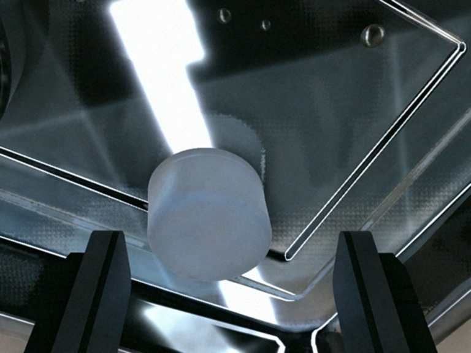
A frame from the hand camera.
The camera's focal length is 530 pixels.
In the gripper's forward direction, the gap from the tips to the spot at [343, 199] measures 2.2 centimeters.
Projected onto the approach axis, the distance from the fingertips to the spot at [50, 110] comes to 2.2 centimeters.
Along where the gripper points, the separation between its tips and the spot at [390, 218] is 2.4 centimeters.
Relative to the gripper, the spot at [50, 110] is on the left.
